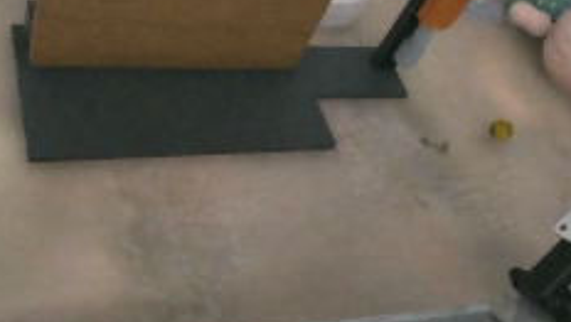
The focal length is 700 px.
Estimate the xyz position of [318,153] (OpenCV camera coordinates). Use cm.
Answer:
(2.6, -0.7, 58.4)

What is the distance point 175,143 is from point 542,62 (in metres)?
0.47

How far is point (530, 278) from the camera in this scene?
262mm

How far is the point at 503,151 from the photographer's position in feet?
2.21

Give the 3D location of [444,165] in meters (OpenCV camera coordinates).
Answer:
(0.139, 0.004, 0.632)

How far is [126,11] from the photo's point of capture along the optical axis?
0.50 meters

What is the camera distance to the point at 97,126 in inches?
19.82

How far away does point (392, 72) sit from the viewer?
0.67m

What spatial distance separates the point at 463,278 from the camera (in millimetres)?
562

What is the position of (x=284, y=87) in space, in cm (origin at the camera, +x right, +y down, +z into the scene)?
(-0.2, -6.4, 60.3)

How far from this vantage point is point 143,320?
17.31 inches

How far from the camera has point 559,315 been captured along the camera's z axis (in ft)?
0.84

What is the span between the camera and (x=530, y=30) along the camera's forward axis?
765mm
